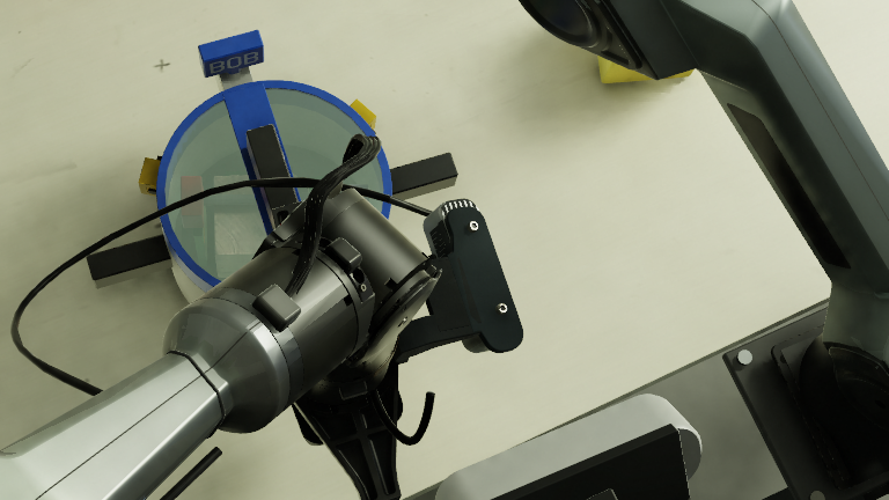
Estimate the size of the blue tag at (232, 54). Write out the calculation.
Real size ~ 3.7 cm
Edge pixels: (200, 63), (263, 46)
Apparent size = sqrt((263 - 200)**2 + (63 - 46)**2) = 65 px
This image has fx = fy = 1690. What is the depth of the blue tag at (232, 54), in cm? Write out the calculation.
Depth = focal length * real size / apparent size = 1690 * 3.7 / 65 = 96.2 cm
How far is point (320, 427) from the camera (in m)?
0.860
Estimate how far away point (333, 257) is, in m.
0.695
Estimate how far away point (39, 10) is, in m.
1.075
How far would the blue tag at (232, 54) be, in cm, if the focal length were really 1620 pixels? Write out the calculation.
Depth = focal length * real size / apparent size = 1620 * 3.7 / 65 = 92.2 cm
